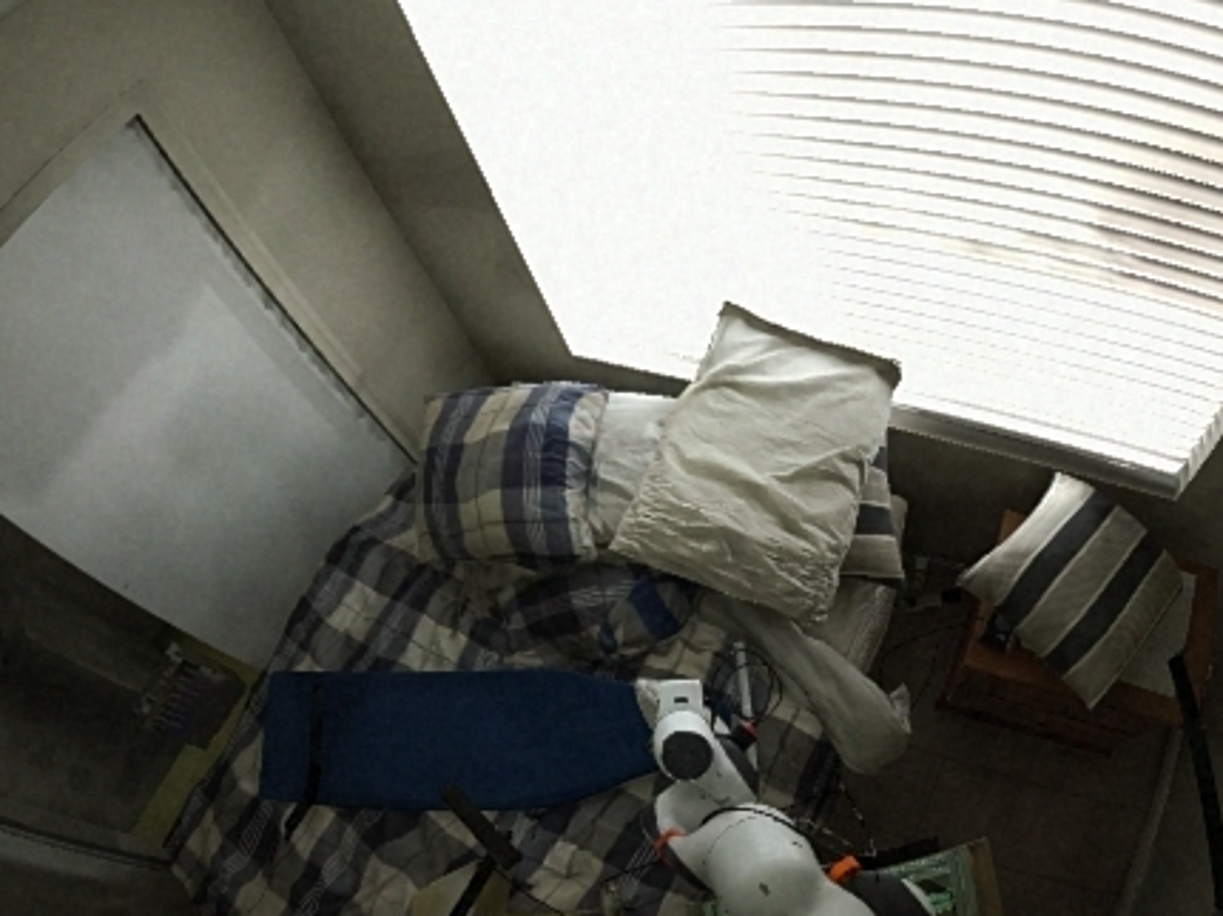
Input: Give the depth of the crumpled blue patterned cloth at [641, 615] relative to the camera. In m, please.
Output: 1.43 metres
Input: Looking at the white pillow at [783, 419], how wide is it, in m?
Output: 0.45 metres
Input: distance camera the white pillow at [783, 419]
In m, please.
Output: 1.36 metres
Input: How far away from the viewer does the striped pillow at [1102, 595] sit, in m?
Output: 1.04 metres
